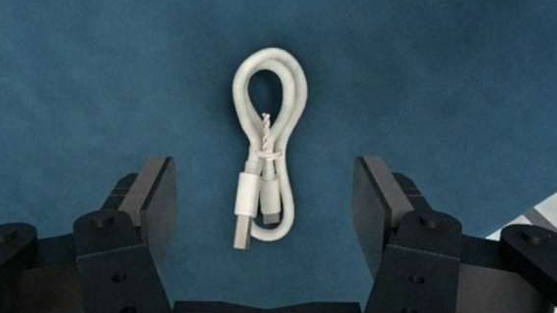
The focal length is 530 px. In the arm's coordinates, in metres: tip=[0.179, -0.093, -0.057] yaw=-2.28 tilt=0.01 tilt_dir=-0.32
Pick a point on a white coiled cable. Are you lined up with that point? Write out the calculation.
White coiled cable: at (290, 110)
Spot straight below the gripper: (263, 142)
Error right in the picture ~ 0.010 m
Error up in the picture ~ 0.013 m
Picture right, in the arm's axes = (cos(yaw), sin(yaw)) = (cos(-2.28), sin(-2.28)) = (-0.651, -0.759)
Picture up, in the arm's axes = (-sin(yaw), cos(yaw)) = (0.759, -0.651)
Move = error right * picture right + error up * picture up = 0.010 * (-0.651, -0.759) + 0.013 * (0.759, -0.651) = (0.003, -0.016) m
Goal = tip + move = (0.179, -0.093) + (0.003, -0.016) = (0.182, -0.109) m
Length of the move = sqrt(0.003**2 + (-0.016)**2) = 0.016 m
Lined up (within 0.02 m)? 0.016 < 0.02, so yes
